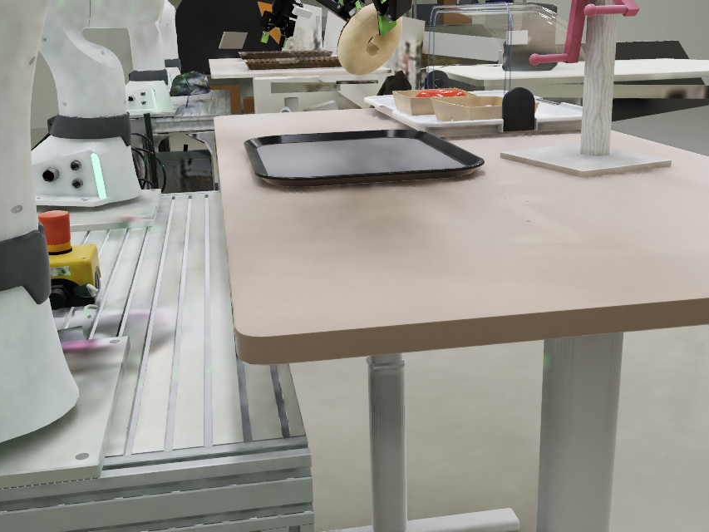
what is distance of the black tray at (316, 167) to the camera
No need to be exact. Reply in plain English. The camera sees the black tray at (316, 167) at a depth of 1.01 meters.
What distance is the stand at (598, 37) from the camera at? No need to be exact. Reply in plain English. The range from the camera to the stand at (598, 37) is 0.97 meters.
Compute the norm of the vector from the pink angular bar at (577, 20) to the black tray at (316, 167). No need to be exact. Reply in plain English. Measured point to point, the pink angular bar at (577, 20) and the black tray at (316, 167) are 0.35 meters apart.
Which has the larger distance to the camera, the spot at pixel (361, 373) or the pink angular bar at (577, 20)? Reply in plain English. From the camera's viewpoint, the farther of the spot at pixel (361, 373) and the pink angular bar at (577, 20) is the spot at pixel (361, 373).
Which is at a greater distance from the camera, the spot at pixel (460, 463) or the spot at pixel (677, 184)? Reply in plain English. Of the spot at pixel (460, 463) and the spot at pixel (677, 184), the camera is farther from the spot at pixel (460, 463).
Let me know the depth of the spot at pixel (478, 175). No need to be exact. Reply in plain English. The camera depth at the spot at pixel (478, 175) is 0.95 meters.
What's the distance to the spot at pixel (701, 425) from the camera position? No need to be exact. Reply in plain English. From where the picture was taken, the spot at pixel (701, 425) is about 2.23 meters away.
